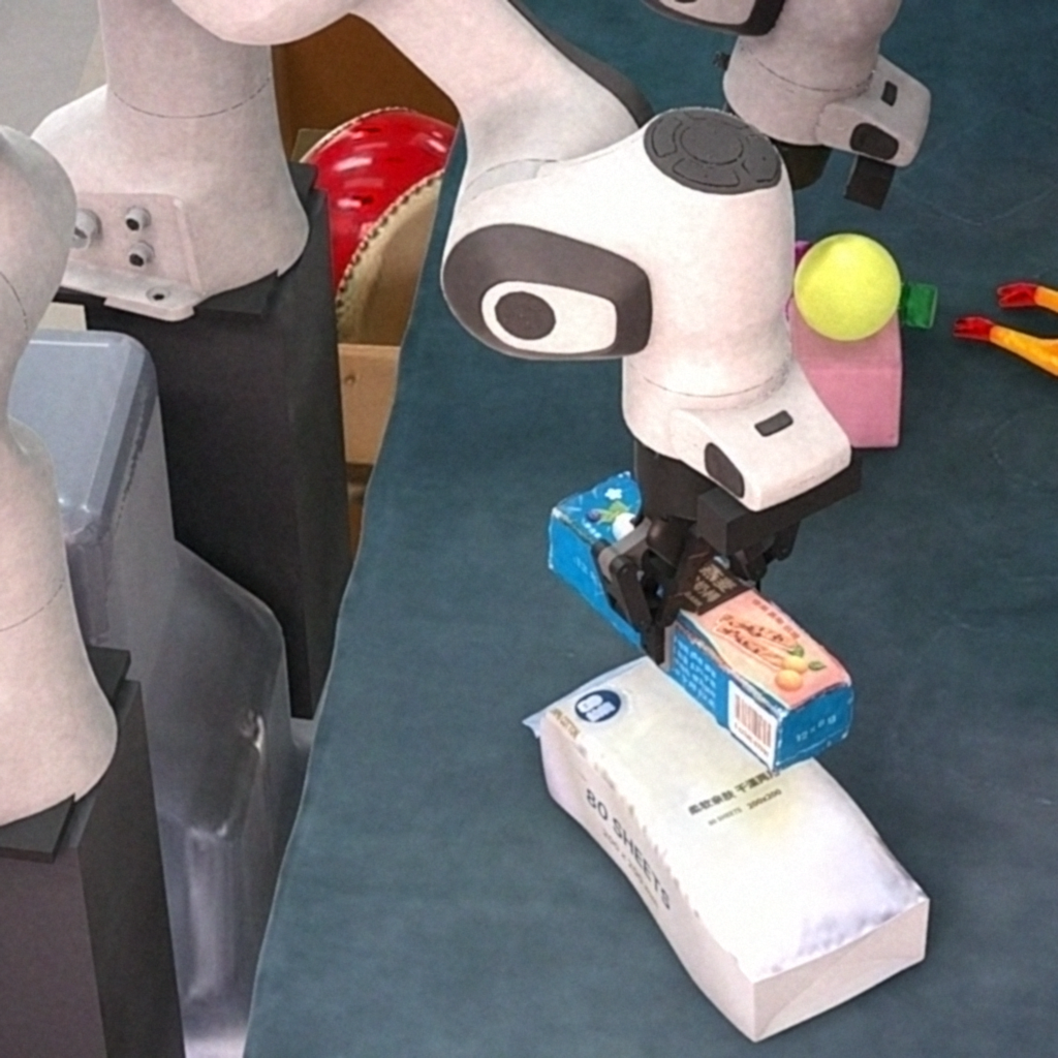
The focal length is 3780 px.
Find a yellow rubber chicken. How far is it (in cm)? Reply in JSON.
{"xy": [1019, 342], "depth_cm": 249.0}
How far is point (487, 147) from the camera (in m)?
1.97
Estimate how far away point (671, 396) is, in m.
1.96
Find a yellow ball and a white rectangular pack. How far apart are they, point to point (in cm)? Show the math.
Yellow ball: pixel (852, 274), depth ≈ 237.2 cm
White rectangular pack: pixel (804, 929), depth ≈ 206.4 cm
Difference across the image ≈ 38.2 cm
Depth difference = 237.2 - 206.4 = 30.8 cm
Straight-line distance = sqrt(difference across the image^2 + depth difference^2) = sqrt(38.2^2 + 30.8^2) = 49.1 cm
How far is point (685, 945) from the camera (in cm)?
210.3
